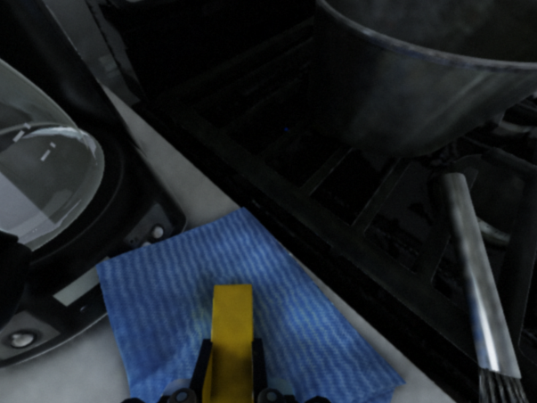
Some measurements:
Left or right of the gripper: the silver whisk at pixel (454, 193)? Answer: Right, judging by the image.
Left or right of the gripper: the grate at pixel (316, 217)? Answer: Right, judging by the image.
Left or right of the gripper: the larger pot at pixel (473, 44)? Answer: Right, judging by the image.
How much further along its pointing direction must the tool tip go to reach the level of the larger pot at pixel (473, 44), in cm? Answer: Still 5.7 cm.
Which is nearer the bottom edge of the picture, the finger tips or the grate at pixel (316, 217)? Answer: The finger tips are closer to the bottom edge than the grate at pixel (316, 217).
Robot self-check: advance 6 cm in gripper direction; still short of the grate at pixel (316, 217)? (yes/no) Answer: no
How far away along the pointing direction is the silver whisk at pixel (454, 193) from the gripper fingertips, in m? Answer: Approx. 0.013 m.
